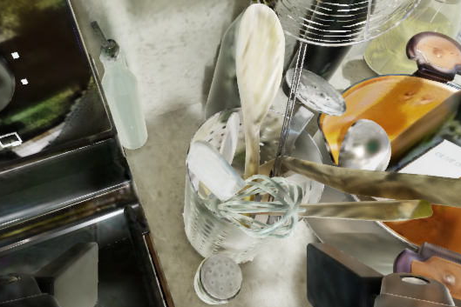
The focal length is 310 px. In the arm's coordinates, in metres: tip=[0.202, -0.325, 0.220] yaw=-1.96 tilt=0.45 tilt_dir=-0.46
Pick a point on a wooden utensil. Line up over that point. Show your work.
Wooden utensil: pixel (400, 185)
Going straight down, the gripper lands at: (185, 299)
Error right in the picture ≈ 0.102 m
Error up in the picture ≈ 0.041 m
Picture right, in the arm's axes = (cos(yaw), sin(yaw)) = (cos(-1.96), sin(-1.96)) = (-0.379, -0.925)
Picture up, in the arm's axes = (-sin(yaw), cos(yaw)) = (0.925, -0.379)
Move = error right × picture right + error up × picture up = 0.102 × (-0.379, -0.925) + 0.041 × (0.925, -0.379) = (-0.001, -0.110) m
New position = tip + move = (0.202, -0.325) + (-0.001, -0.110) = (0.201, -0.435) m
Length of the move = √((-0.001)² + (-0.110)²) = 0.110 m
Lined up before moving (within 0.02 m)? 0.110 ≥ 0.02, so no
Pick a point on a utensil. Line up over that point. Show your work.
Utensil: pixel (231, 126)
Going straight down, the gripper lands at: (185, 299)
Error right in the picture ≈ 0.037 m
Error up in the picture ≈ 0.137 m
Picture right, in the arm's axes = (cos(yaw), sin(yaw)) = (cos(-1.96), sin(-1.96)) = (-0.379, -0.925)
Picture up, in the arm's axes = (-sin(yaw), cos(yaw)) = (0.925, -0.379)
Move = error right × picture right + error up × picture up = 0.037 × (-0.379, -0.925) + 0.137 × (0.925, -0.379) = (0.113, -0.086) m
New position = tip + move = (0.202, -0.325) + (0.113, -0.086) = (0.315, -0.411) m
Length of the move = √(0.113² + (-0.086)²) = 0.142 m
Lined up before moving (within 0.02 m)? 0.142 ≥ 0.02, so no
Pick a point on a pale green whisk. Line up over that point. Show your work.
Pale green whisk: pixel (216, 205)
Going straight down, the gripper lands at: (185, 299)
Error right in the picture ≈ 0.026 m
Error up in the picture ≈ 0.077 m
Picture right, in the arm's axes = (cos(yaw), sin(yaw)) = (cos(-1.96), sin(-1.96)) = (-0.379, -0.925)
Picture up, in the arm's axes = (-sin(yaw), cos(yaw)) = (0.925, -0.379)
Move = error right × picture right + error up × picture up = 0.026 × (-0.379, -0.925) + 0.077 × (0.925, -0.379) = (0.061, -0.053) m
New position = tip + move = (0.202, -0.325) + (0.061, -0.053) = (0.263, -0.378) m
Length of the move = √(0.061² + (-0.053)²) = 0.081 m
Lined up before moving (within 0.02 m)? 0.081 ≥ 0.02, so no
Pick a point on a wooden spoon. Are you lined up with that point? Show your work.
Wooden spoon: pixel (263, 67)
Going straight down, the gripper lands at: (185, 299)
Error right in the picture ≈ 0.048 m
Error up in the picture ≈ 0.139 m
Picture right, in the arm's axes = (cos(yaw), sin(yaw)) = (cos(-1.96), sin(-1.96)) = (-0.379, -0.925)
Picture up, in the arm's axes = (-sin(yaw), cos(yaw)) = (0.925, -0.379)
Move = error right × picture right + error up × picture up = 0.048 × (-0.379, -0.925) + 0.139 × (0.925, -0.379) = (0.110, -0.097) m
New position = tip + move = (0.202, -0.325) + (0.110, -0.097) = (0.312, -0.422) m
Length of the move = √(0.110² + (-0.097)²) = 0.147 m
Lined up (within 0.02 m)? 0.147 ≥ 0.02, so no
